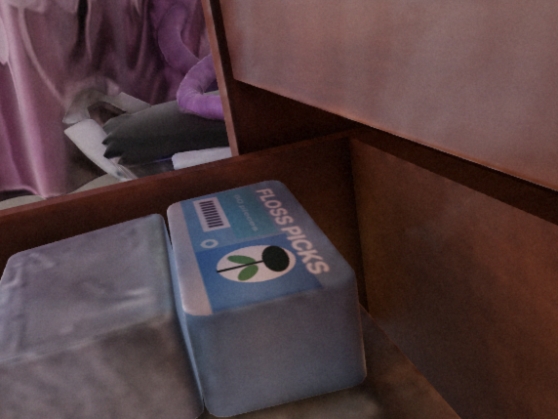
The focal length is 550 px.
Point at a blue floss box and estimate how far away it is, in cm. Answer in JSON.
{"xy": [298, 345], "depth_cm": 14.7}
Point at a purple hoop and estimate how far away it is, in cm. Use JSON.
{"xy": [197, 85], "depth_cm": 84.0}
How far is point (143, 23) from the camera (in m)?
0.929
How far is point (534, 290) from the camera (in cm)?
13.4
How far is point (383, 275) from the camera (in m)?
0.234
